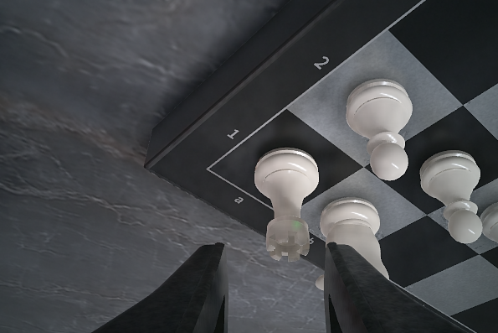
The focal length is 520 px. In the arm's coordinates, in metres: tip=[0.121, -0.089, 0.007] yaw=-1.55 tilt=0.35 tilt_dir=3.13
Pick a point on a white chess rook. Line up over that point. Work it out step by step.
White chess rook: pixel (277, 166)
Where the gripper would land: (276, 241)
Offset right in the image ≈ 0.000 m
Offset up in the image ≈ 0.008 m
Image right, in the arm's axes = (cos(yaw), sin(yaw)) = (cos(-1.55), sin(-1.55)) = (0.021, -1.000)
Image up, in the arm's axes = (-sin(yaw), cos(yaw)) = (1.000, 0.021)
Move = offset right · image right + offset up · image up = 0.000 · (0.021, -1.000) + 0.008 · (1.000, 0.021) = (0.008, 0.000) m
Target = tip + move = (0.121, -0.089) + (0.008, 0.000) = (0.129, -0.089) m
Distance to move = √(0.008² + 0.000²) = 0.008 m
Already lined up (within 0.02 m)? 0.008 < 0.02, so yes
